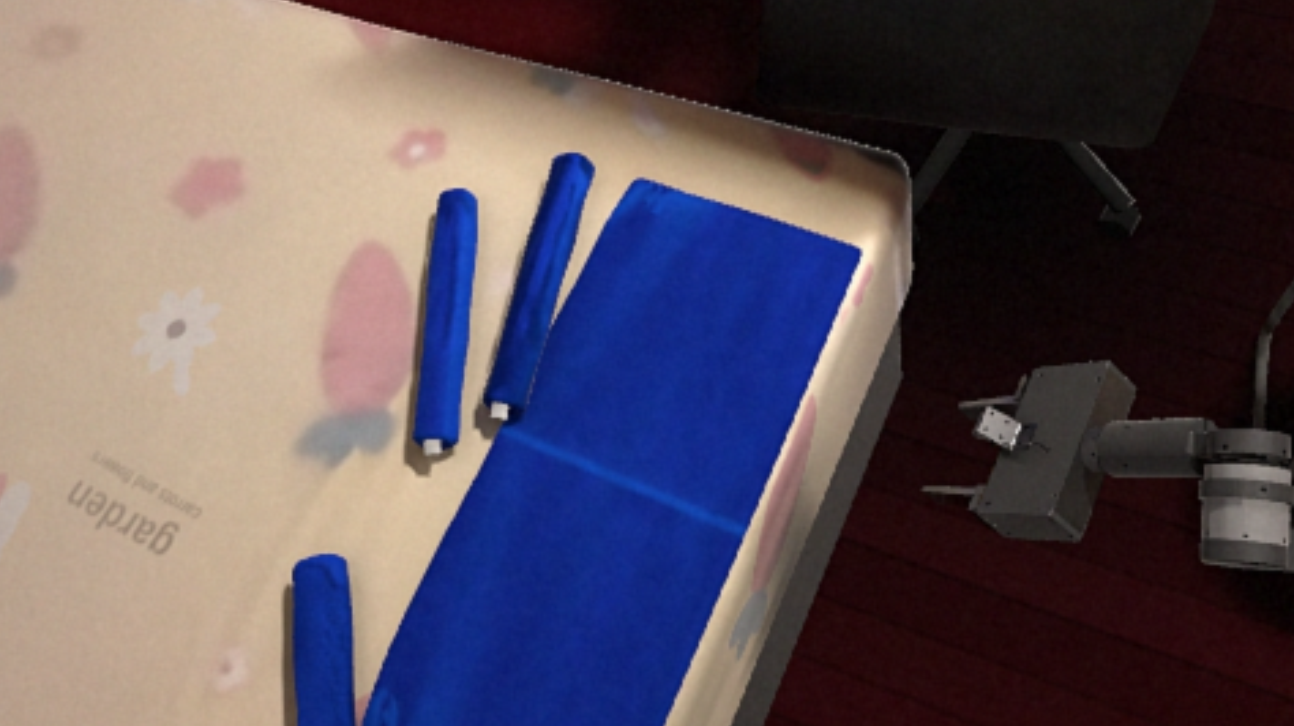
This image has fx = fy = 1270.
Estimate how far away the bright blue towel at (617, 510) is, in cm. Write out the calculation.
True size ≈ 29.4 cm
Opposite edges: (486, 455), (733, 560)
Size in pixels = sqrt((733 - 486)^2 + (560 - 455)^2) = 268 px
Depth = focal length * true size / size in pixels = 1270 * 29.4 / 268 = 139.3 cm
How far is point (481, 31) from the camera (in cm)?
238.6
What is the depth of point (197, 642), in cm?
133.9
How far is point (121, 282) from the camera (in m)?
1.59
